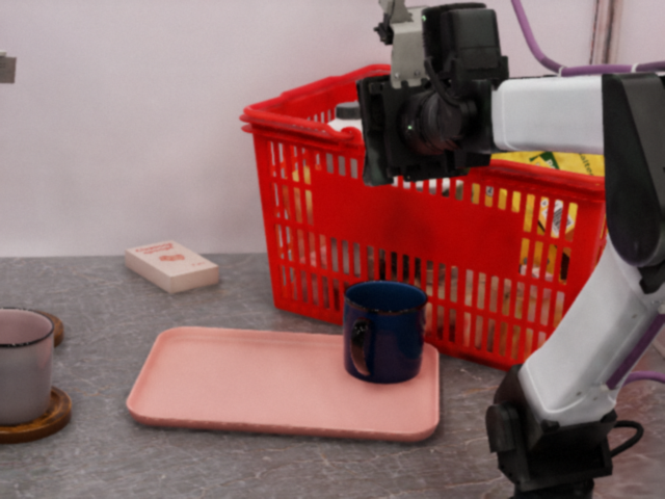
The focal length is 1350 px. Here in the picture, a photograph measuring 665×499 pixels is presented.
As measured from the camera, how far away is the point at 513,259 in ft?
4.56

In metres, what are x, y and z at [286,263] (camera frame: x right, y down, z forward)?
(-0.053, 0.016, 1.557)

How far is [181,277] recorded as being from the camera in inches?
64.07

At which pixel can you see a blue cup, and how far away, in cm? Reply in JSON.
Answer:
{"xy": [378, 357], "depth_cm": 138.5}

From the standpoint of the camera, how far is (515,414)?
104.9 cm

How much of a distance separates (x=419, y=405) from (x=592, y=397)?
1.226ft

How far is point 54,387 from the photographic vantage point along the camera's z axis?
4.425 feet

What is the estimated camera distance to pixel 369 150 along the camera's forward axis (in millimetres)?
1242

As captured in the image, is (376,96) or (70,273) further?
(70,273)

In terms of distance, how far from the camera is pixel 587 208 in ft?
4.34

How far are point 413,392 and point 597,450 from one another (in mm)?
339

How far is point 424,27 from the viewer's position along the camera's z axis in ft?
3.76

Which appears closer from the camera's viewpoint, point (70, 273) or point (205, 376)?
point (205, 376)

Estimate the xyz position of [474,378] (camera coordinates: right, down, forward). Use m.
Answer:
(0.150, 0.137, 1.431)

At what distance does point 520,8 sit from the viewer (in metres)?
1.09

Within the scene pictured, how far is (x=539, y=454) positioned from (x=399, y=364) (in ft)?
1.16

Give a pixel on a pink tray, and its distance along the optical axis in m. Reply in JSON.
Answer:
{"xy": [264, 376], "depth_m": 1.409}

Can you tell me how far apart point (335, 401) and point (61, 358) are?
1.008 ft

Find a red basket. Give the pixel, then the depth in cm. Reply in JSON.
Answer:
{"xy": [354, 204], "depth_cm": 147.4}

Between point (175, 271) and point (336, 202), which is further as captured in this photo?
point (175, 271)
